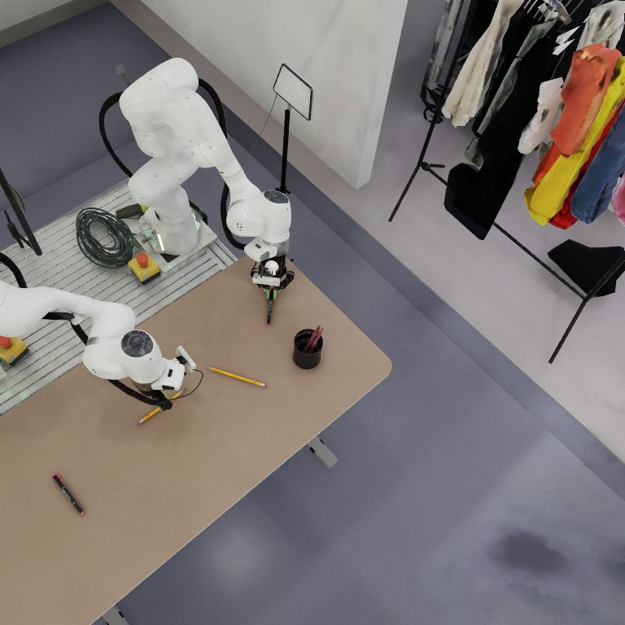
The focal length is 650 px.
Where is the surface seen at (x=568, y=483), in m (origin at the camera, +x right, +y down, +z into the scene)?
(1.067, 0.714, 2.692)

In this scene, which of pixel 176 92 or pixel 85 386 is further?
pixel 85 386

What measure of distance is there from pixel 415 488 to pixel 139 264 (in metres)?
1.42

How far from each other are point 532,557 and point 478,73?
6.088ft

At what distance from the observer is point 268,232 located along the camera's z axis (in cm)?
180.5

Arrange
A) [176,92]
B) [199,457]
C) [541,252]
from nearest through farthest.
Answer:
[176,92] < [199,457] < [541,252]

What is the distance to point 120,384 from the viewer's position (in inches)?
62.29

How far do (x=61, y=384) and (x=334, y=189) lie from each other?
1.98 m

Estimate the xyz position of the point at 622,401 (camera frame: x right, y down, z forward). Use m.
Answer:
(1.390, 0.400, 2.899)

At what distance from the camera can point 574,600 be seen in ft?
8.09

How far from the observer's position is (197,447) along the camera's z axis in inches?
69.12

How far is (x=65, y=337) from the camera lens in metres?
2.04

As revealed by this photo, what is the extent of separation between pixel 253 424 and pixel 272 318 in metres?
0.34

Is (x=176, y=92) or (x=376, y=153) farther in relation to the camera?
(x=376, y=153)

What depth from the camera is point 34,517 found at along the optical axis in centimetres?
163.8

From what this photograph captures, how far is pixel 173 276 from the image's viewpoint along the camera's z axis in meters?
2.18

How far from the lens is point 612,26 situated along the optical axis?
2003 mm

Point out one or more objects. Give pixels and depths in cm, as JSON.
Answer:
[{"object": "emergency stop button", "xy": [143, 267], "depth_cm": 211.3}]
